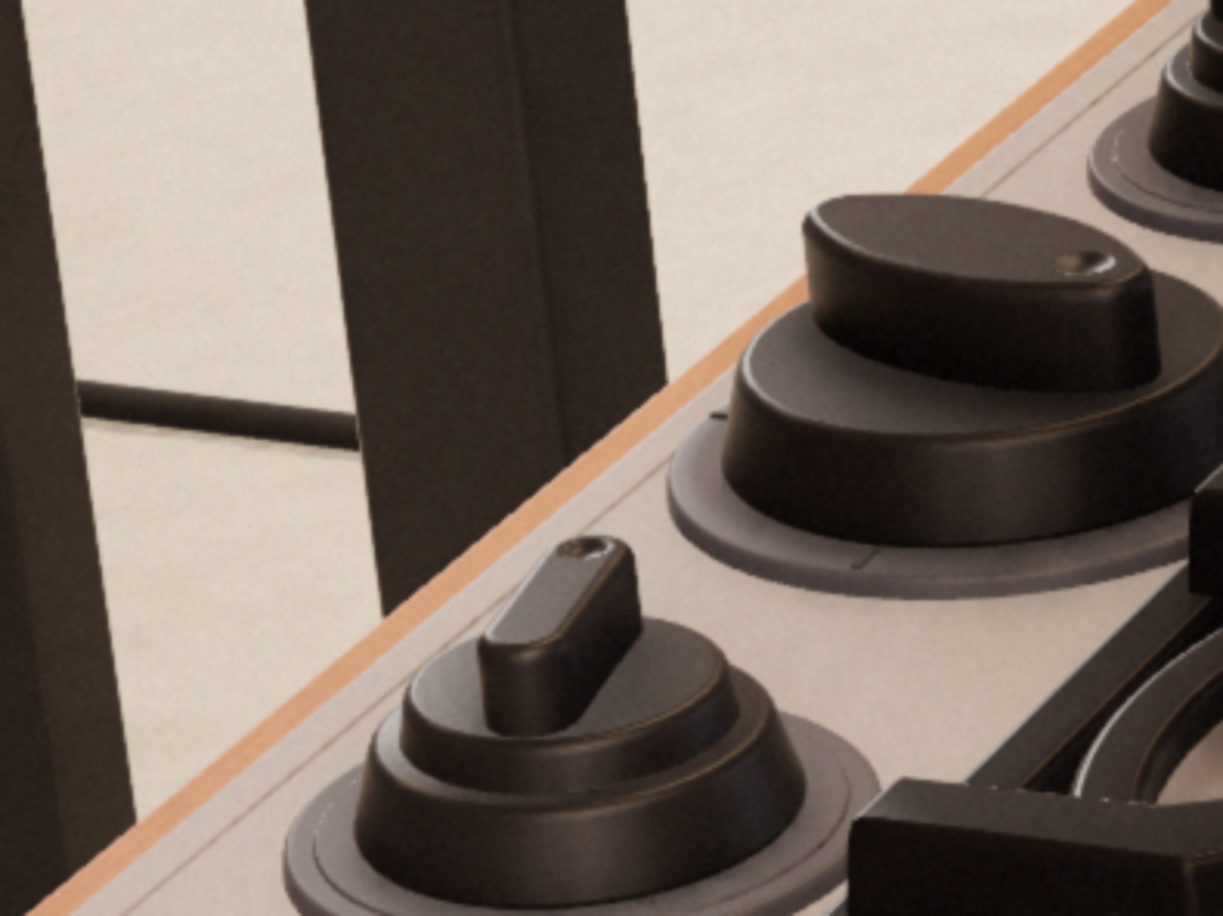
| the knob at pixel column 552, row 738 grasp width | 3 centimetres |
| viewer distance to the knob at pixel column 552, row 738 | 63 centimetres |
